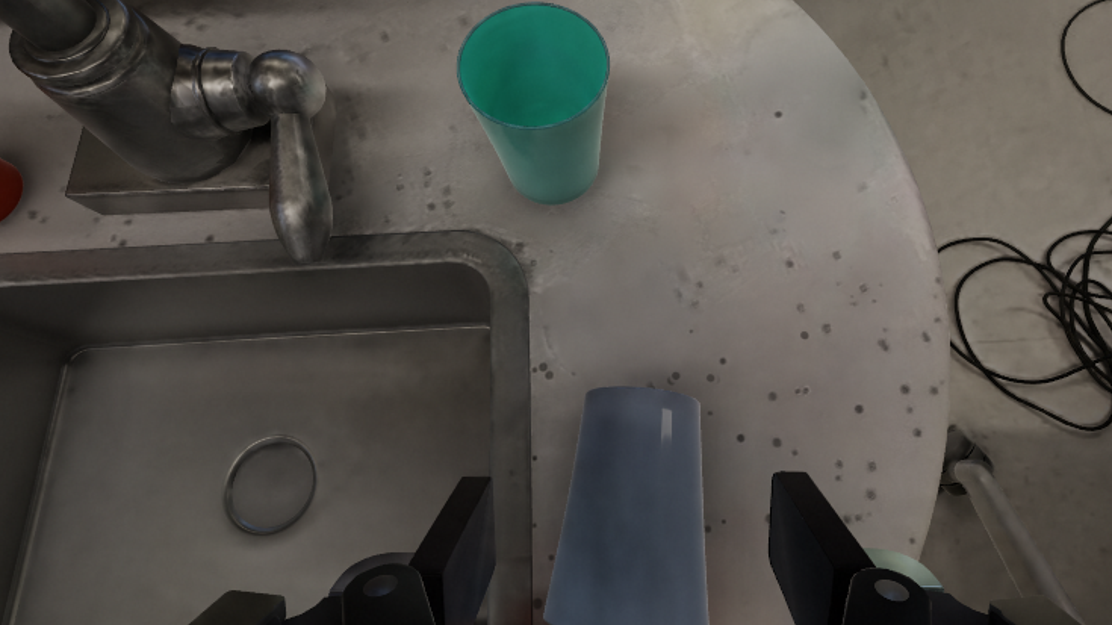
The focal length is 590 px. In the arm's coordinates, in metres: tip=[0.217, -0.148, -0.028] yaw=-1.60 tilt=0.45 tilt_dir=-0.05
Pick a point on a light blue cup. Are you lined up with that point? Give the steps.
Light blue cup: pixel (628, 447)
Going straight down, the gripper lands at: (628, 500)
Error right in the picture ≈ 0.001 m
Error up in the picture ≈ 0.014 m
Picture right, in the arm's axes = (cos(yaw), sin(yaw)) = (cos(-1.60), sin(-1.60)) = (-0.029, -1.000)
Picture up, in the arm's axes = (-sin(yaw), cos(yaw)) = (1.000, -0.029)
Move = error right × picture right + error up × picture up = 0.001 × (-0.029, -1.000) + 0.014 × (1.000, -0.029) = (0.014, -0.001) m
New position = tip + move = (0.217, -0.148) + (0.014, -0.001) = (0.231, -0.149) m
Length of the move = √(0.014² + (-0.001)²) = 0.014 m
Lined up (within 0.02 m)? 0.014 < 0.02, so yes
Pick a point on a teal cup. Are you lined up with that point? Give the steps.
Teal cup: pixel (537, 106)
Going straight down, the gripper lands at: (628, 500)
Error right in the picture ≈ -0.035 m
Error up in the picture ≈ 0.146 m
Picture right, in the arm's axes = (cos(yaw), sin(yaw)) = (cos(-1.60), sin(-1.60)) = (-0.029, -1.000)
Picture up, in the arm's axes = (-sin(yaw), cos(yaw)) = (1.000, -0.029)
Move = error right × picture right + error up × picture up = -0.035 × (-0.029, -1.000) + 0.146 × (1.000, -0.029) = (0.147, 0.031) m
New position = tip + move = (0.217, -0.148) + (0.147, 0.031) = (0.364, -0.117) m
Length of the move = √(0.147² + 0.031²) = 0.150 m
Lined up (within 0.02 m)? 0.150 ≥ 0.02, so no
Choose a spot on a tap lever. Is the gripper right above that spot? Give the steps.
Tap lever: pixel (297, 221)
Going straight down, the gripper lands at: (628, 500)
Error right in the picture ≈ -0.114 m
Error up in the picture ≈ 0.089 m
Picture right, in the arm's axes = (cos(yaw), sin(yaw)) = (cos(-1.60), sin(-1.60)) = (-0.029, -1.000)
Picture up, in the arm's axes = (-sin(yaw), cos(yaw)) = (1.000, -0.029)
Move = error right × picture right + error up × picture up = -0.114 × (-0.029, -1.000) + 0.089 × (1.000, -0.029) = (0.092, 0.111) m
New position = tip + move = (0.217, -0.148) + (0.092, 0.111) = (0.309, -0.037) m
Length of the move = √(0.092² + 0.111²) = 0.144 m
Lined up (within 0.02 m)? 0.144 ≥ 0.02, so no
